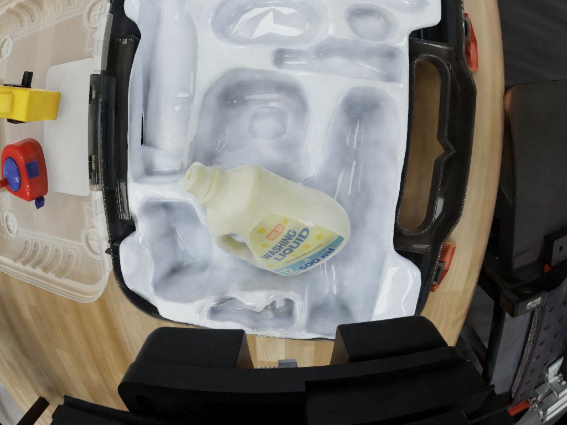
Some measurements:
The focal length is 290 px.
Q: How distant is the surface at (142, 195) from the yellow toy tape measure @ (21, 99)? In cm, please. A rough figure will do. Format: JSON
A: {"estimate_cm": 15}
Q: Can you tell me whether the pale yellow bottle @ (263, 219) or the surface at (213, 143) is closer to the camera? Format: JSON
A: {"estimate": "pale yellow bottle @ (263, 219)"}
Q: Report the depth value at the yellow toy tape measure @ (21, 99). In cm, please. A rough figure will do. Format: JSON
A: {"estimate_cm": 15}
